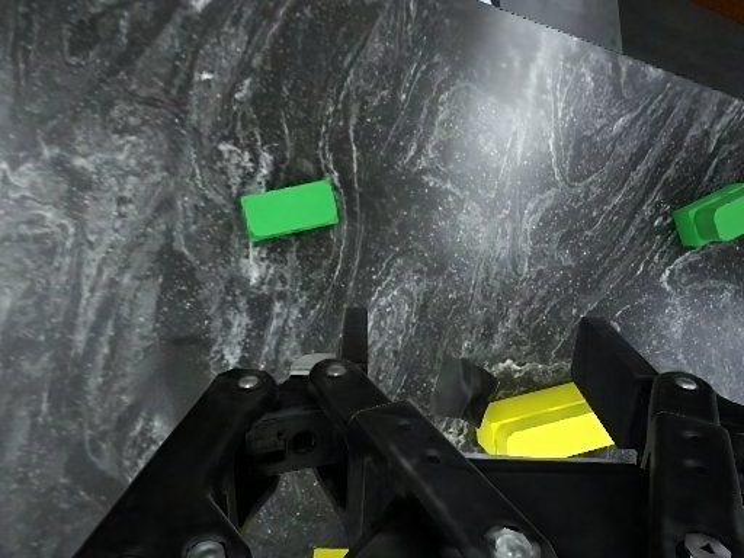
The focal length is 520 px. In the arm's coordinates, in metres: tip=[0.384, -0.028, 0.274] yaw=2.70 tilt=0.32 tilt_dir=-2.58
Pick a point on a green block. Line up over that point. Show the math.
Green block: pixel (720, 212)
Spot straight below the gripper: (358, 275)
Gap right in the image: about 0.277 m
Gap up in the image: about 0.058 m
Image right, in the arm's axes = (cos(yaw), sin(yaw)) = (cos(2.70), sin(2.70)) = (-0.904, 0.427)
Image up, in the arm's axes = (-sin(yaw), cos(yaw)) = (-0.427, -0.904)
Move = gap right * image right + gap up * image up = 0.277 * (-0.904, 0.427) + 0.058 * (-0.427, -0.904) = (-0.275, 0.066) m
Target = tip + move = (0.384, -0.028) + (-0.275, 0.066) = (0.109, 0.038) m
Length of the move = sqrt((-0.275)^2 + 0.066^2) = 0.283 m
Already lined up (within 0.02 m)? 0.283 >= 0.02, so no
